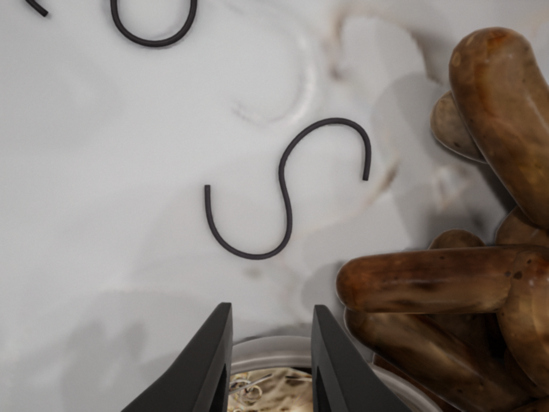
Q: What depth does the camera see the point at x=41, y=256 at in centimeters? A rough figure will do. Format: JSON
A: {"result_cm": 24}
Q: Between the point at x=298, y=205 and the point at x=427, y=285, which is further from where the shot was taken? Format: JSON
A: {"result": "point at x=298, y=205"}
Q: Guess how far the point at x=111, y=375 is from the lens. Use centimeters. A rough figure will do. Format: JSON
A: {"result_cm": 26}
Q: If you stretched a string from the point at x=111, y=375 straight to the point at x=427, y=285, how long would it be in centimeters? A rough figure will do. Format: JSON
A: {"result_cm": 20}
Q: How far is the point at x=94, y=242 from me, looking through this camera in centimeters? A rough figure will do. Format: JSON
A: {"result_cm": 24}
